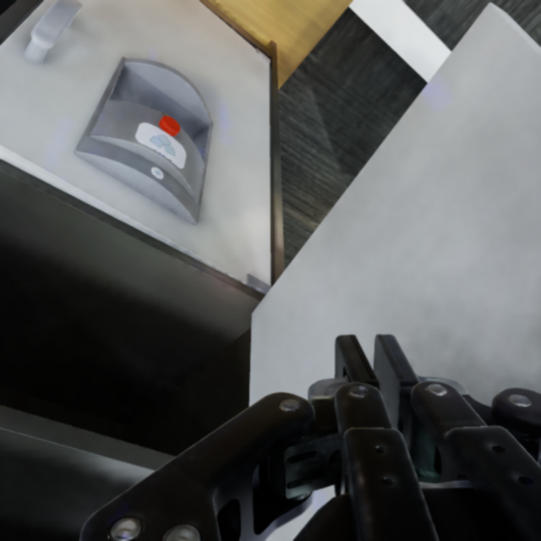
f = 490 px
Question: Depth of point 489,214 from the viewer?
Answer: 197 millimetres

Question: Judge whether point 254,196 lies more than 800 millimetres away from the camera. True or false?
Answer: False

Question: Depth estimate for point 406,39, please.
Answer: 1067 millimetres

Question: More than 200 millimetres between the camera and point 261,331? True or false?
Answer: True

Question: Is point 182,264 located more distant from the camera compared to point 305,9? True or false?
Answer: False

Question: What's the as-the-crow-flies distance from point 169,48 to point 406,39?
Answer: 698 millimetres

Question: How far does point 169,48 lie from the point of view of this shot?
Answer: 563 millimetres

